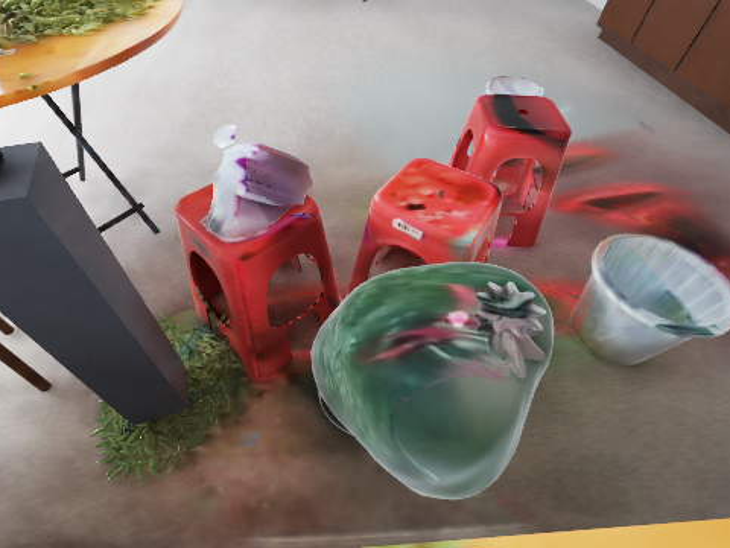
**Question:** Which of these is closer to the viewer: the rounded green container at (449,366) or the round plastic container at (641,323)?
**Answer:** The rounded green container.

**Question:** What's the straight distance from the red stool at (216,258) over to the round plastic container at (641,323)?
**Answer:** 1109mm.

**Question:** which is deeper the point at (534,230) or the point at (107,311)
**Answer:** The point at (534,230).

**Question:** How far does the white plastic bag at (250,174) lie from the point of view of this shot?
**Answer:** 824mm.

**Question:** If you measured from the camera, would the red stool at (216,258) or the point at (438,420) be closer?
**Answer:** The point at (438,420).

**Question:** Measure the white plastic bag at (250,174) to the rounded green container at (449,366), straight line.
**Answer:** 580mm.

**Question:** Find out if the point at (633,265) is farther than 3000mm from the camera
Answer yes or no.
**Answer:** No.

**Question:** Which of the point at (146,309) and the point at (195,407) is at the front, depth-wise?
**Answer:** The point at (146,309).

